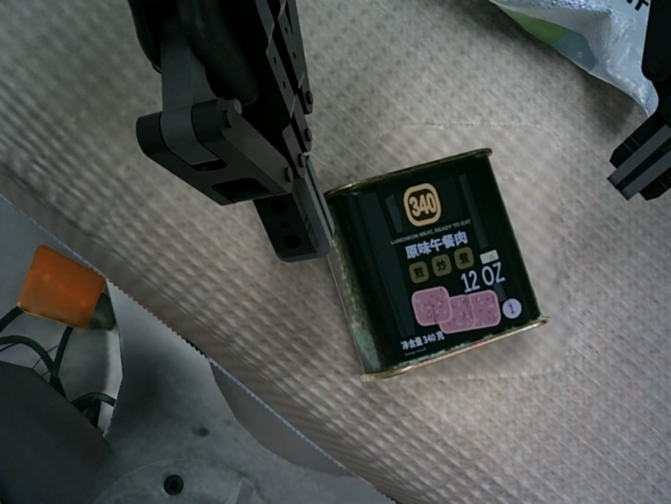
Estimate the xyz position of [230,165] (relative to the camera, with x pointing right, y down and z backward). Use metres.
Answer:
(-0.031, -0.025, -0.230)

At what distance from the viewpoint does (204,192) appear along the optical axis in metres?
0.250

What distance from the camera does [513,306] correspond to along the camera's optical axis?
1.231ft

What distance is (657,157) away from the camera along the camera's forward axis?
328mm

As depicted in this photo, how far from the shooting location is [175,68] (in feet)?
0.713

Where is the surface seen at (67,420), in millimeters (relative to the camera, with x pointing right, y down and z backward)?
(-265, 167, -780)

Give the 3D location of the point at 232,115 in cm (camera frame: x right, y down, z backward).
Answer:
(-2.8, -3.7, -21.5)

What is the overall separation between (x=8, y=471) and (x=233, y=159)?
0.215 meters

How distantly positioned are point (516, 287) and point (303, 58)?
0.153m

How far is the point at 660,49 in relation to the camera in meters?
0.311

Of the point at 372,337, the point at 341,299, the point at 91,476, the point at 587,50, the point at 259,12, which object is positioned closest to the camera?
the point at 259,12

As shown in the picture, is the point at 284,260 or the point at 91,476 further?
the point at 91,476

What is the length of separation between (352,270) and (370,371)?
50mm

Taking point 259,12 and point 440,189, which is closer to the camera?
point 259,12

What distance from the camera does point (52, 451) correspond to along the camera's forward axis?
0.514 m

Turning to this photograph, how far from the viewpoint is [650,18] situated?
0.309 meters

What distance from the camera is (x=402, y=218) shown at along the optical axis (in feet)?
1.211

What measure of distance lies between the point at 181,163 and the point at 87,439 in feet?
2.032

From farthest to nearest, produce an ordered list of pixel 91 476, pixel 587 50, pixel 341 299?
pixel 91 476 > pixel 587 50 > pixel 341 299

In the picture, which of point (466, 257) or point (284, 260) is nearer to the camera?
point (284, 260)

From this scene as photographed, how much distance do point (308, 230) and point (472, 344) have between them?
0.377ft

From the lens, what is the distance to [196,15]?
0.214 m

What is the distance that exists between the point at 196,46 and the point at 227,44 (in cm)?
1.3
